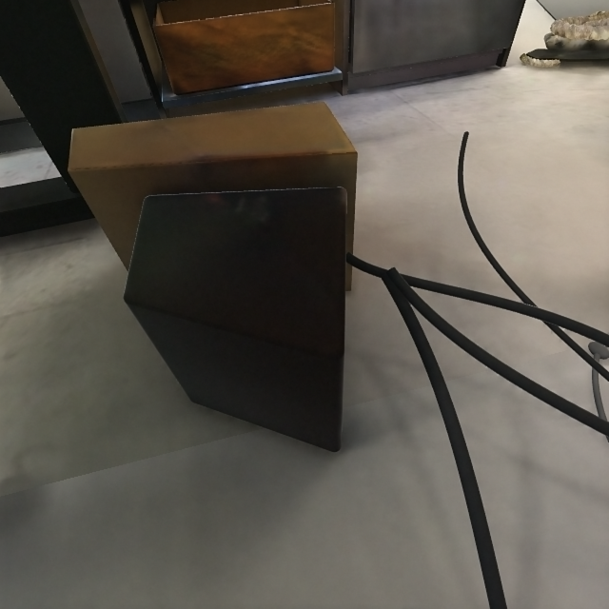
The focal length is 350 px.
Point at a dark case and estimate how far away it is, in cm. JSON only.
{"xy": [256, 316], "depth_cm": 16.5}
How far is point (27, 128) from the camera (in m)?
0.585
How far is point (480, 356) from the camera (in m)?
0.197
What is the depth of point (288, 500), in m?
0.219
